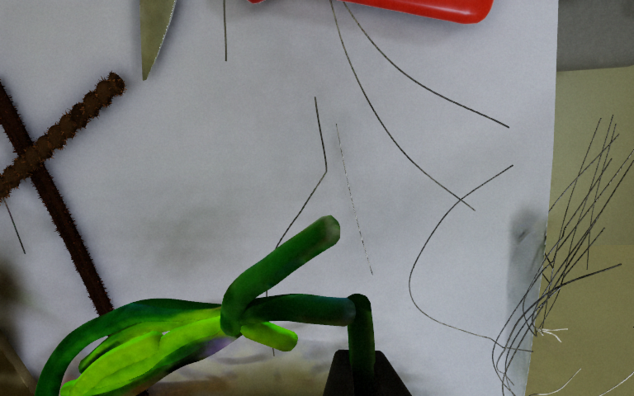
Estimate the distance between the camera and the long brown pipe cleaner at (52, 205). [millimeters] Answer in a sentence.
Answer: The camera sees the long brown pipe cleaner at (52, 205) at a depth of 226 millimetres.
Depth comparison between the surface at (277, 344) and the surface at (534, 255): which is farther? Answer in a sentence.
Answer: Measured from the camera, the farther of the surface at (277, 344) and the surface at (534, 255) is the surface at (534, 255).
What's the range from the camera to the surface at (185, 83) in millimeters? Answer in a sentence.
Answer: The surface at (185, 83) appears at a camera distance of 205 millimetres.
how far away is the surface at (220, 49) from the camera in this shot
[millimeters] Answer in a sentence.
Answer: The surface at (220, 49) appears at a camera distance of 197 millimetres.
